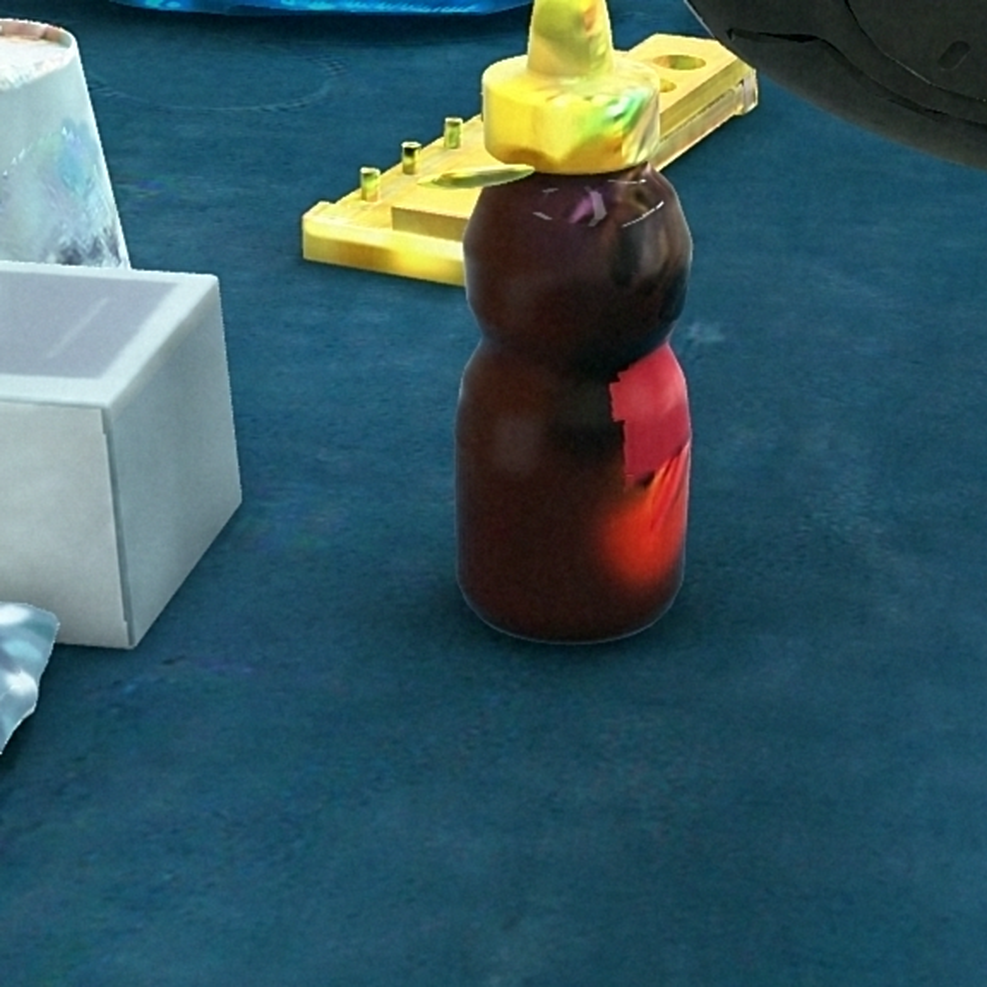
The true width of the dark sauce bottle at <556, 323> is 2.0 in.
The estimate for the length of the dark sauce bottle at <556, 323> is 4.3 in.
